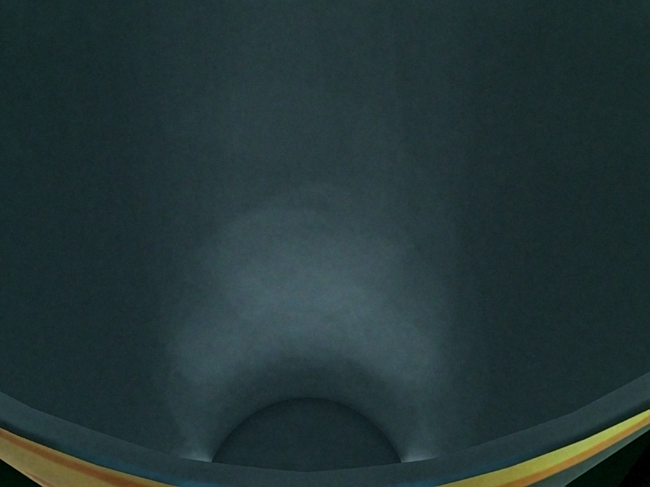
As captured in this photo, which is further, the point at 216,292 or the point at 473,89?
the point at 216,292

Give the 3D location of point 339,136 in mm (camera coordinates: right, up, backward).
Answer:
(3, 19, -84)

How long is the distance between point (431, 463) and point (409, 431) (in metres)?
0.135

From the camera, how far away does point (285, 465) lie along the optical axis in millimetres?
155

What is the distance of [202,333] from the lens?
11.3 centimetres

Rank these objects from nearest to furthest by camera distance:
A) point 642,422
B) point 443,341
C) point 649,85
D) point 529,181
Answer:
point 642,422, point 649,85, point 529,181, point 443,341

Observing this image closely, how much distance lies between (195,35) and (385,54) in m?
0.027

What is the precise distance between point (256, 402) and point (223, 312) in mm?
59

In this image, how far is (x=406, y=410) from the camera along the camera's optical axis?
0.138m

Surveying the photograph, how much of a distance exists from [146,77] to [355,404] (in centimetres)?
12.9

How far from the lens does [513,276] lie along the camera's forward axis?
7.5cm

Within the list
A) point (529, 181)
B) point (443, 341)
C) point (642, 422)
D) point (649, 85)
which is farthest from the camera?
point (443, 341)

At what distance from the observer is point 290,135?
84 millimetres

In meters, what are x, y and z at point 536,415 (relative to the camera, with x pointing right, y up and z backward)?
(0.027, -0.022, -0.062)

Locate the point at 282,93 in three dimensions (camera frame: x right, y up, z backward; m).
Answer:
(-0.007, 0.024, -0.078)

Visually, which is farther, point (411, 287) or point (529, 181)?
point (411, 287)

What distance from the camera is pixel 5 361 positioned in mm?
45

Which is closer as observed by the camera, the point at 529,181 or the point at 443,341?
the point at 529,181

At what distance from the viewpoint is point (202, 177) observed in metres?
0.084

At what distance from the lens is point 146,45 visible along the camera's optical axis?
0.063 metres

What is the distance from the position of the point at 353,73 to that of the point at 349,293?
0.058 meters

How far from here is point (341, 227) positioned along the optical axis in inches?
4.01

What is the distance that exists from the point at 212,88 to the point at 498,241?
0.165 ft
